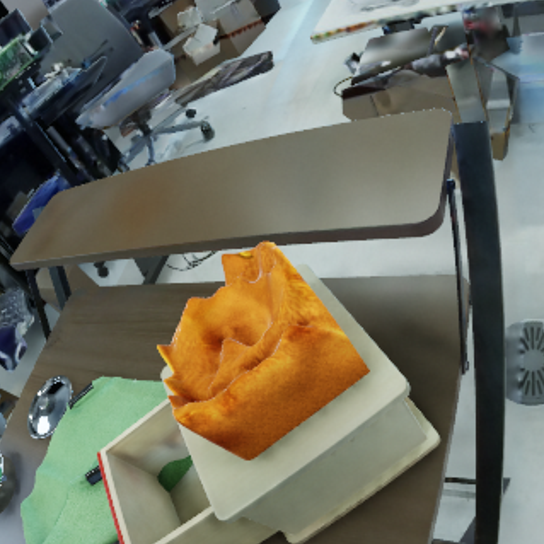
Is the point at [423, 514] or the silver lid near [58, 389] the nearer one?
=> The point at [423, 514].
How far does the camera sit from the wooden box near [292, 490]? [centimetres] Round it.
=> Roughly 30cm.
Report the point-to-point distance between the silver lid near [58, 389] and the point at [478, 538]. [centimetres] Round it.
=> Roughly 59cm.
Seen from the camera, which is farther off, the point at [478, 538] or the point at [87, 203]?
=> The point at [87, 203].
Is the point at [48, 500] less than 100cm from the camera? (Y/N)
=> Y.
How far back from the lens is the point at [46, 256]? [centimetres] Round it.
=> Roughly 61cm.
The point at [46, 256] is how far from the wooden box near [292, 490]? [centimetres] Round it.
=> Roughly 47cm.
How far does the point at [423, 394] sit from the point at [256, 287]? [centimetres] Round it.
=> Roughly 19cm.
